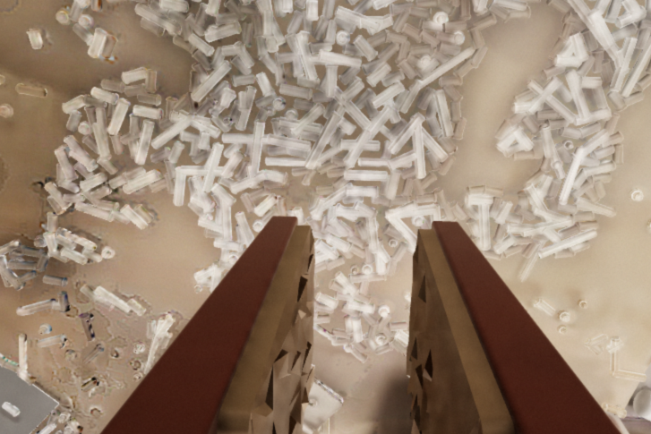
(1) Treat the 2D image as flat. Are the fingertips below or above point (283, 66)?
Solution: below
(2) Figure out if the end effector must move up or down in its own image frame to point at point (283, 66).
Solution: up
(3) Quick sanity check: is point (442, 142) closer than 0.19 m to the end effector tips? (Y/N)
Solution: Y
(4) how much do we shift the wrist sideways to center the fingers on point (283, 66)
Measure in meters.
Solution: left by 0.025 m
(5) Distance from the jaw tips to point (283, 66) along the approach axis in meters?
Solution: 0.095 m
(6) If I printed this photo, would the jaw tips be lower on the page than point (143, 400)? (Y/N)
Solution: N
